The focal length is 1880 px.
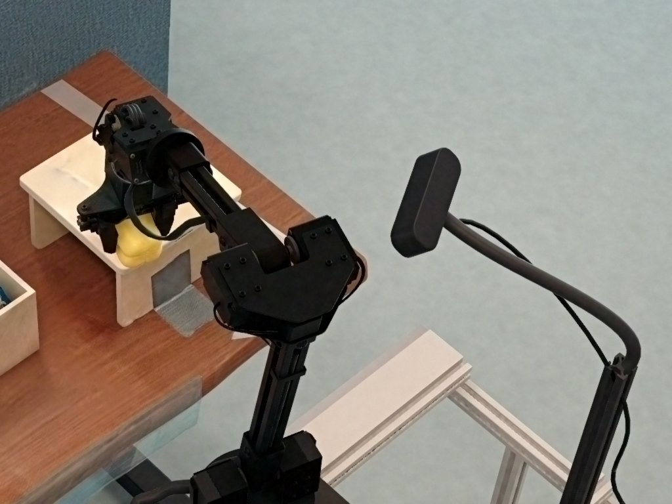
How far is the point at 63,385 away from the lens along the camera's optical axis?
1743 millimetres

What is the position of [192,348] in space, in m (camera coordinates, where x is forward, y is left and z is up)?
(1.783, 0.136, -0.092)

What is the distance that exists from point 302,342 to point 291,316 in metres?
0.040

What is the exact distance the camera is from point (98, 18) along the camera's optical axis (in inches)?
78.71

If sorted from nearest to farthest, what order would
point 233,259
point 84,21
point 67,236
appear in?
point 233,259 → point 67,236 → point 84,21

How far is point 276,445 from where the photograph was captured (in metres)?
1.472

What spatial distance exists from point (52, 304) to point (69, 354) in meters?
0.062

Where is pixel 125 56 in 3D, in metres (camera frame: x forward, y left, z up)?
(2.079, 0.233, 0.215)

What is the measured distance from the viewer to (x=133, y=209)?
4.923 ft

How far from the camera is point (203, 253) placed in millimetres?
1813

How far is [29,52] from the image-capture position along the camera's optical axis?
194.6cm

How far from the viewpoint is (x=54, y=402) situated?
1729 mm

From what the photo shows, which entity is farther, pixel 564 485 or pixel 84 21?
pixel 84 21

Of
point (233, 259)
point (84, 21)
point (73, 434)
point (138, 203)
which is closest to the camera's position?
point (233, 259)

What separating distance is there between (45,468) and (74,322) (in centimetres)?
16.7

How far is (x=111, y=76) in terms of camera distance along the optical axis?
200.7cm

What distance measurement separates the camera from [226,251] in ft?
4.292

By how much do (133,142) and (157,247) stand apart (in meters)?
0.200

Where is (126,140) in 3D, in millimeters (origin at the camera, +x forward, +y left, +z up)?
(1459, 162, 86)

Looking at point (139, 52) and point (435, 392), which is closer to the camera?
point (435, 392)

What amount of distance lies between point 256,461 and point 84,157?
44.4 centimetres

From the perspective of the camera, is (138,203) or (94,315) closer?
(138,203)

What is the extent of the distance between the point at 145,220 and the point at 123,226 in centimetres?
2.0
